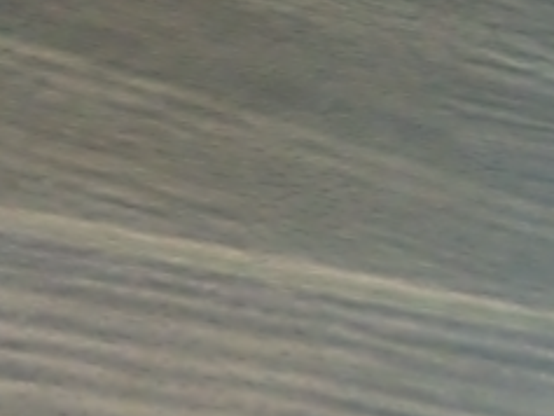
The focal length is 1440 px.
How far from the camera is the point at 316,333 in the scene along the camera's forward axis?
221 millimetres

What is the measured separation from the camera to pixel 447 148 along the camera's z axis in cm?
22.1

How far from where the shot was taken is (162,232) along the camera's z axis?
21.8 centimetres

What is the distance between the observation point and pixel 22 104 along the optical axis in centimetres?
21.6

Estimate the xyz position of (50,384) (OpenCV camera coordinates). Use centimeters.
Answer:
(-3.4, 2.7, 21.9)

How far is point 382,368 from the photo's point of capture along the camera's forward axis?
0.22 m

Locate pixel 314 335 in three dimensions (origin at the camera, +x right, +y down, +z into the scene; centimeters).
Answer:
(0.6, 2.0, 22.1)

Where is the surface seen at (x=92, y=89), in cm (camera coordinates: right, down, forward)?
(-2.8, -1.8, 21.6)

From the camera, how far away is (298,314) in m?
0.22

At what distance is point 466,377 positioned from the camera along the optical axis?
0.22 meters

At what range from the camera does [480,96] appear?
0.22 metres

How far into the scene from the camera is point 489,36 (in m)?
0.22
